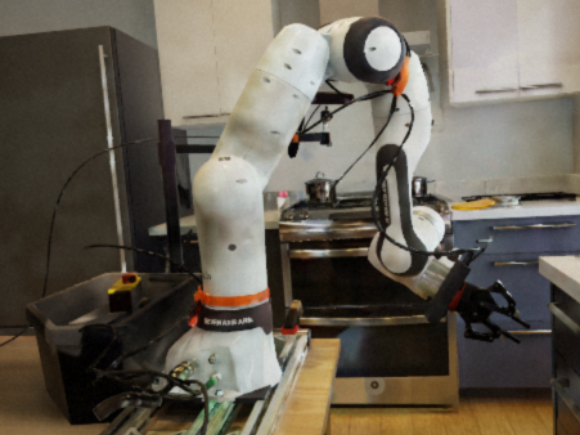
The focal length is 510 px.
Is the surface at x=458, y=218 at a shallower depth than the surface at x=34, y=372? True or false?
False
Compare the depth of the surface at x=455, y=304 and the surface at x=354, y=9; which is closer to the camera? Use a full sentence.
In the comparison between the surface at x=455, y=304 and the surface at x=354, y=9, the closer to the camera is the surface at x=455, y=304.
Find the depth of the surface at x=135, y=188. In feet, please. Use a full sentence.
The range from the camera to the surface at x=135, y=188 is 8 feet.
